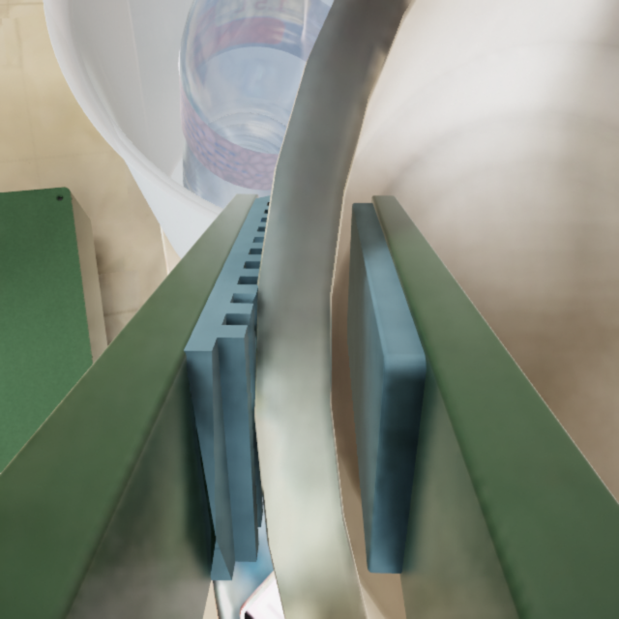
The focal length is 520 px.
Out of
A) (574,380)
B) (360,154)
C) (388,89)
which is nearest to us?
(388,89)

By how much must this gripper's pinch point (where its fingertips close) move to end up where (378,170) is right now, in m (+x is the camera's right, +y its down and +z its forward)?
(0.015, -0.025, 0.034)

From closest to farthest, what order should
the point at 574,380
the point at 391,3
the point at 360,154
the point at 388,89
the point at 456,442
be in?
the point at 456,442 → the point at 391,3 → the point at 388,89 → the point at 360,154 → the point at 574,380

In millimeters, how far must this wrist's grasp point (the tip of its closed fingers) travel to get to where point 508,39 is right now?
72

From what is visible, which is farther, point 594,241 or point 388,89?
point 594,241

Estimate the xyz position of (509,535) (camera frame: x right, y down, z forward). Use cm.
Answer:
(0.9, 1.0, 2.3)

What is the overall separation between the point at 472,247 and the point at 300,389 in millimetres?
96

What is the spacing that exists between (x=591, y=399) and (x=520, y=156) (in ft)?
0.211

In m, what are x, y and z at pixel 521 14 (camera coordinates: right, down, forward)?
(0.042, -0.059, 0.104)

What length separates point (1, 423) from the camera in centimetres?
93.5

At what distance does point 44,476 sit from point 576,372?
0.436 feet

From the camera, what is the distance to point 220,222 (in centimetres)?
6.5

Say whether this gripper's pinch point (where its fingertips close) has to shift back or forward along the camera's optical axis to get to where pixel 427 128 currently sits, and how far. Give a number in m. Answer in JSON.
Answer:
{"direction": "forward", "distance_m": 0.039}

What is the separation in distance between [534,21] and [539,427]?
109 millimetres

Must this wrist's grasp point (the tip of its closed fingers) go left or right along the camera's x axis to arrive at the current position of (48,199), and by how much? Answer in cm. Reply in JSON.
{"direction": "left", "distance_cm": 49.9}

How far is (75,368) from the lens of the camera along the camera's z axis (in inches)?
38.23

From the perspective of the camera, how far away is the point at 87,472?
0.026 meters

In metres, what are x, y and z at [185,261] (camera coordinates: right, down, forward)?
(-0.013, -0.005, 0.053)

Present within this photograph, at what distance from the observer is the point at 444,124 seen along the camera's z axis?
4.90 inches

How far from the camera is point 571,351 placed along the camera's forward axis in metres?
0.132

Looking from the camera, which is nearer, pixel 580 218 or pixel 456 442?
pixel 456 442

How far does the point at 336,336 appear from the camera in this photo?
119 mm

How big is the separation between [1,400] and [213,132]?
894mm

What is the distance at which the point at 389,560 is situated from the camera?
0.046 metres

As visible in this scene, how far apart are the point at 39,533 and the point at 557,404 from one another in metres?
0.130

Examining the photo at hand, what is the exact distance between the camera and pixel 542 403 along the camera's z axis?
3.1cm
